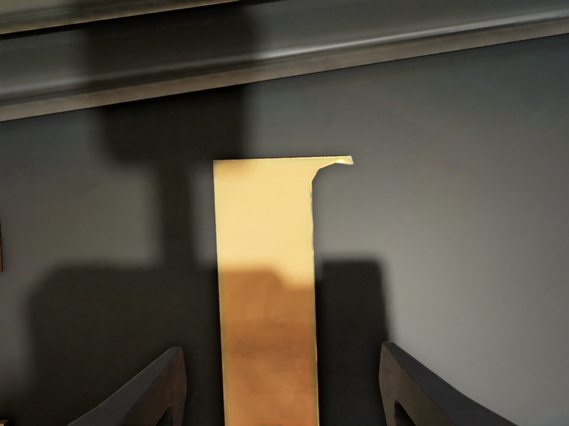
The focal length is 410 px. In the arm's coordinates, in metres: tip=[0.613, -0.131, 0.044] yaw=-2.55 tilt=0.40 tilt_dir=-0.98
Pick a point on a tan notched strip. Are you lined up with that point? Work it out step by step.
Tan notched strip: pixel (262, 381)
Spot straight below the gripper: (282, 347)
Gap right in the image: about -0.007 m
Gap up in the image: about -0.010 m
Image right, in the arm's axes = (cos(yaw), sin(yaw)) = (cos(-2.55), sin(-2.55)) = (-0.830, -0.558)
Image up, in the arm's axes = (-sin(yaw), cos(yaw)) = (0.558, -0.830)
Move = gap right * image right + gap up * image up = -0.007 * (-0.830, -0.558) + (-0.010) * (0.558, -0.830) = (0.000, 0.012) m
Target = tip + move = (0.613, -0.131) + (0.000, 0.012) = (0.613, -0.119) m
Length of the move = sqrt(0.000^2 + 0.012^2) = 0.012 m
Lined up (within 0.02 m)? 0.012 < 0.02, so yes
